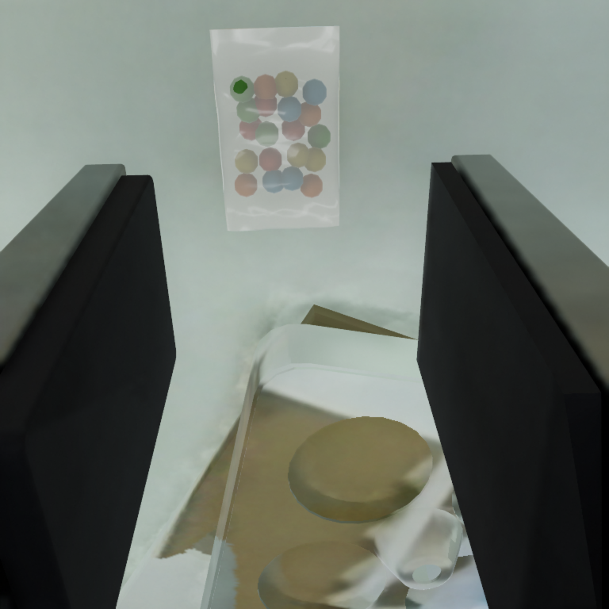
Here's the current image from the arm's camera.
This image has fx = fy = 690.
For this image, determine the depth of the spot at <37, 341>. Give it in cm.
The distance from the camera to the spot at <37, 341> is 4.3 cm.

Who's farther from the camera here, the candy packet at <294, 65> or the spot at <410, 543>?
Of the two, the candy packet at <294, 65> and the spot at <410, 543>, the farther is the spot at <410, 543>.

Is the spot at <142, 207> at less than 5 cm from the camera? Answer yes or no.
No.

